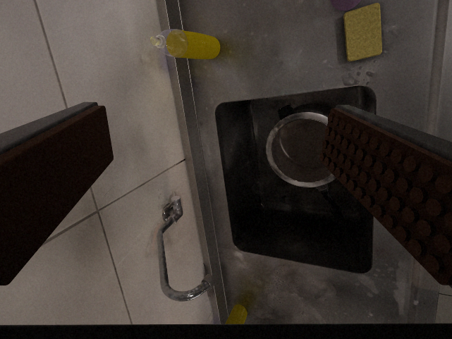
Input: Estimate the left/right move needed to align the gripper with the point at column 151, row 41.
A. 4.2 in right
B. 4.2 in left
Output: B
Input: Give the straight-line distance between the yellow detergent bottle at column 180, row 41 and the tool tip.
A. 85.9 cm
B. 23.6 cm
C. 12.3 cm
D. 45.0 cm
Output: D
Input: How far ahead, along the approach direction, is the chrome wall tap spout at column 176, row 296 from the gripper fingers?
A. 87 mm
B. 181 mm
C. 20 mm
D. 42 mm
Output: B
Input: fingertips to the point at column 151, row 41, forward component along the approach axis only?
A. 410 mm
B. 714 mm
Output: A
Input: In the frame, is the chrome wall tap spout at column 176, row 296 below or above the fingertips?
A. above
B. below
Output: B
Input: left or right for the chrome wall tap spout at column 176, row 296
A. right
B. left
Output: B
